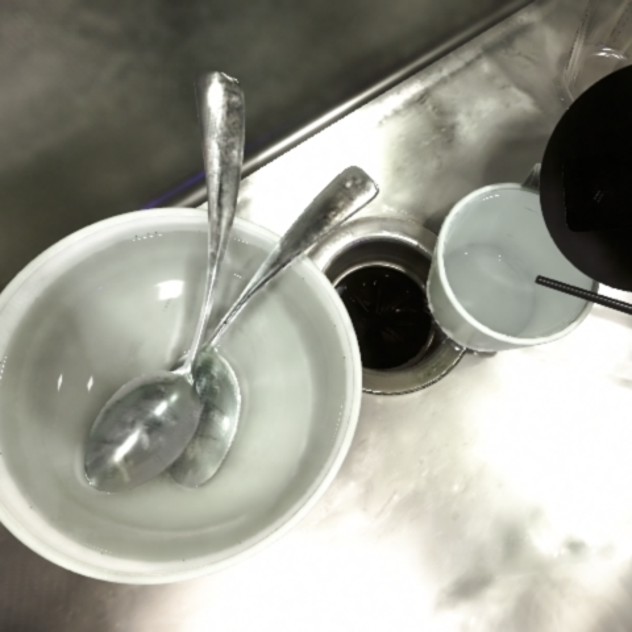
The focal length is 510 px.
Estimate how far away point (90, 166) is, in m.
0.24
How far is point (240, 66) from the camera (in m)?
0.26
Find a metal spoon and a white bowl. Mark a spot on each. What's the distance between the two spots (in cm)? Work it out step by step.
Metal spoon: at (223, 136), depth ≈ 23.1 cm
White bowl: at (182, 483), depth ≈ 22.7 cm
Offset across the image ≈ 15.8 cm
Depth offset = 23.1 − 22.7 = 0.4 cm
Straight-line distance = √(offset across the image² + depth offset²) = √(15.8² + 0.4²) = 15.8 cm
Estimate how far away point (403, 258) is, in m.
0.36
